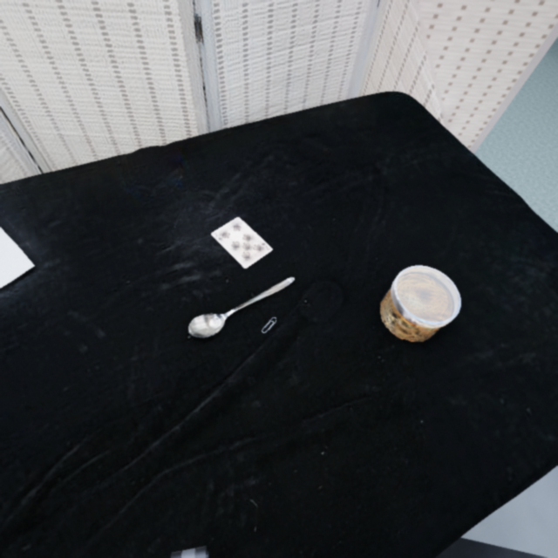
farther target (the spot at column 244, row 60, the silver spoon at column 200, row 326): the spot at column 244, row 60
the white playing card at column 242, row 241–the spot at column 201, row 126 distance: 43.9cm
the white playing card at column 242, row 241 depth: 53.5cm
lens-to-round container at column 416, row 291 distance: 43.8cm
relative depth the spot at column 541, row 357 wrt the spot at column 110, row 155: -45.4cm
